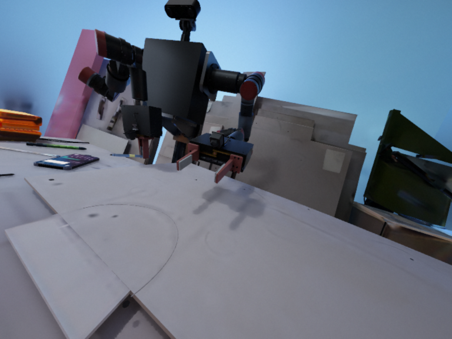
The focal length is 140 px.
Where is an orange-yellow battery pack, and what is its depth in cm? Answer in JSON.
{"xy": [12, 116], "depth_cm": 47.9}
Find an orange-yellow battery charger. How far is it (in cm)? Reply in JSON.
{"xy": [30, 137], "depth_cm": 52.5}
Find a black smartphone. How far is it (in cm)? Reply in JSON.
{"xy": [69, 165], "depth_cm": 40.6}
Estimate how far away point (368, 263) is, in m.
0.271
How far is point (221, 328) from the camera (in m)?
0.130
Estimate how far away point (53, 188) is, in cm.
26.0
